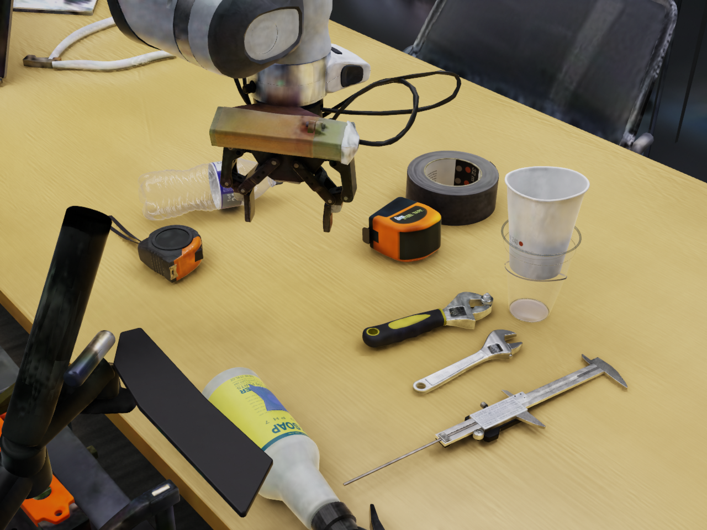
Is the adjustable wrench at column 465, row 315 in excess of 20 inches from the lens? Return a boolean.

True

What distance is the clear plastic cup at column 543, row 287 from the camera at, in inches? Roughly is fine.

42

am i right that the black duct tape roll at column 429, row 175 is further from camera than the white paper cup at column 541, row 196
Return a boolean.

True

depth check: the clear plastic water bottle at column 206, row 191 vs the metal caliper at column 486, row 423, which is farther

clear plastic water bottle

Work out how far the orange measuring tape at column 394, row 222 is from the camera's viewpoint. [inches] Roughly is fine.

47

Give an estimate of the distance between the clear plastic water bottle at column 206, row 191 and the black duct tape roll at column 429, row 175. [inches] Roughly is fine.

12

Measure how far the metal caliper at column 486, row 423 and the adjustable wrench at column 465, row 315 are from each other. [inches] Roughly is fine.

7

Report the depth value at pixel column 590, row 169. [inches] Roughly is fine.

56

